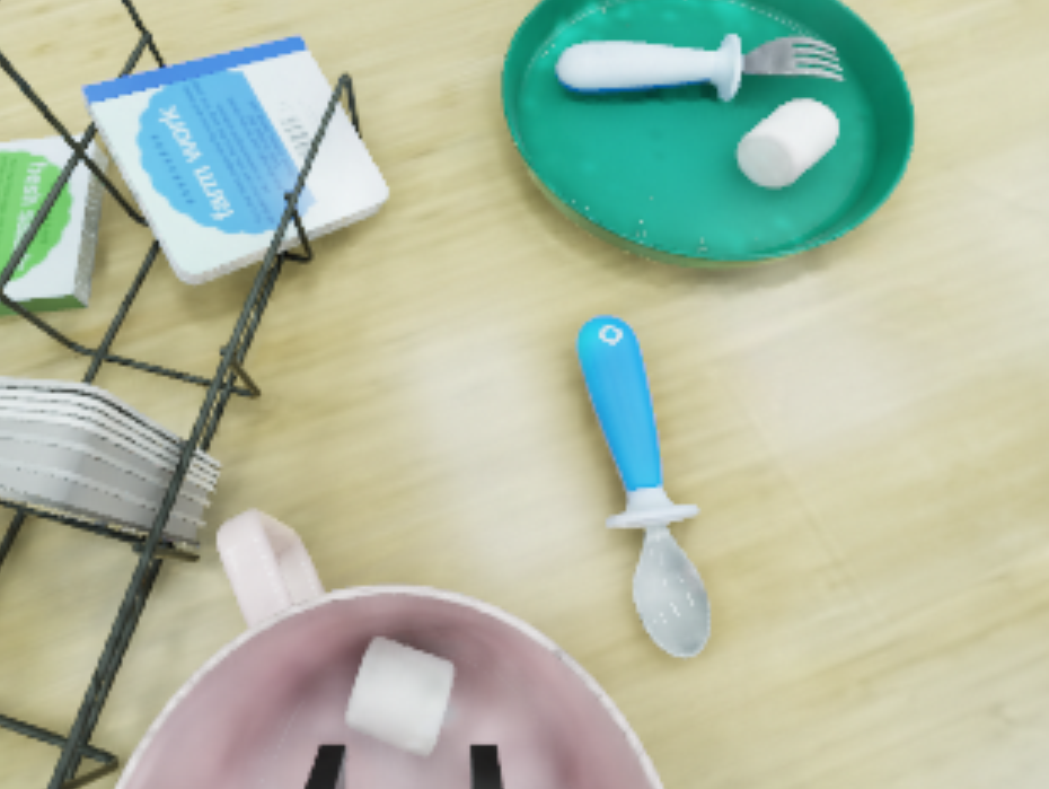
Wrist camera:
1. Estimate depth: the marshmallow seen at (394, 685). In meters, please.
That's 0.194 meters.
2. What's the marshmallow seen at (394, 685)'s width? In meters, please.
I'd say 0.028 meters.
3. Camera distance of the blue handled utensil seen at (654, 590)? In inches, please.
I'd say 9.1 inches.
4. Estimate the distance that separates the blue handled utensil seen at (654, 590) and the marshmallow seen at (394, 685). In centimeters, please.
I'd say 9.9 centimeters.
